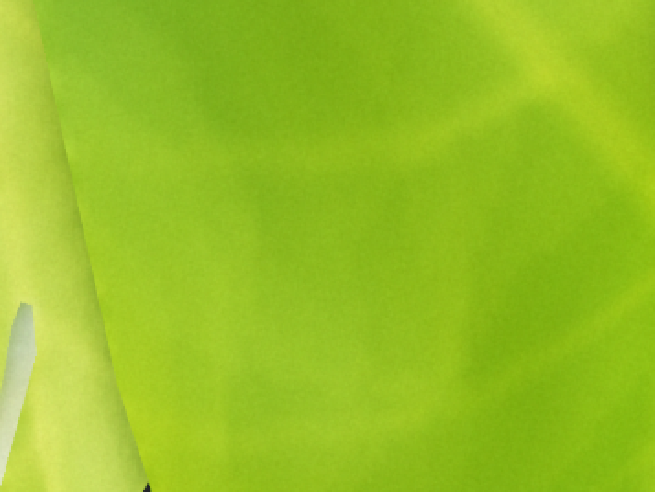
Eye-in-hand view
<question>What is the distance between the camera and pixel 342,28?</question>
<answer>3.1 cm</answer>
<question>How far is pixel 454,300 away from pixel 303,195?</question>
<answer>0.6 cm</answer>
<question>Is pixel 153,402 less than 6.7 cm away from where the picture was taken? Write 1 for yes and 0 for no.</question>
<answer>1</answer>
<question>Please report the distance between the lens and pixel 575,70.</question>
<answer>3.7 cm</answer>
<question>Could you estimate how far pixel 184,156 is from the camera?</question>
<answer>3.0 cm</answer>
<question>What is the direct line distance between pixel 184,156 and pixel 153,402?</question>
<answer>0.6 cm</answer>
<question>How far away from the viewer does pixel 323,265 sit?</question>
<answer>3.3 cm</answer>
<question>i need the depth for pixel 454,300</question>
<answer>3.6 cm</answer>
